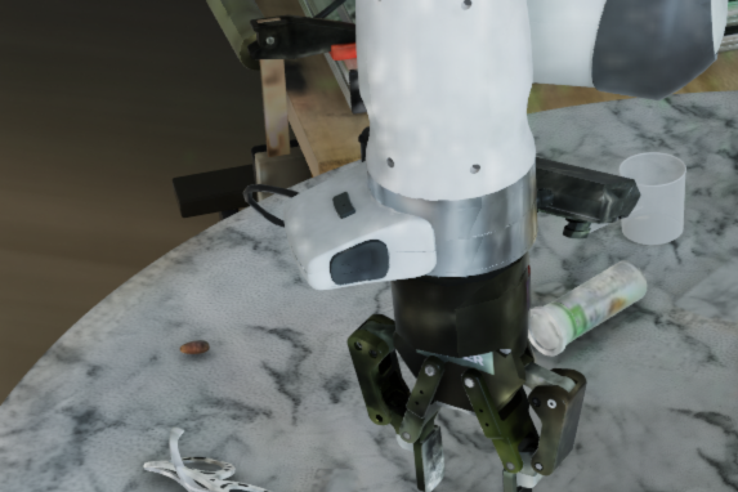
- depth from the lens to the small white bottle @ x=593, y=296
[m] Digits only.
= 1.42
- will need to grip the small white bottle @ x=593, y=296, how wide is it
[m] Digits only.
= 0.03
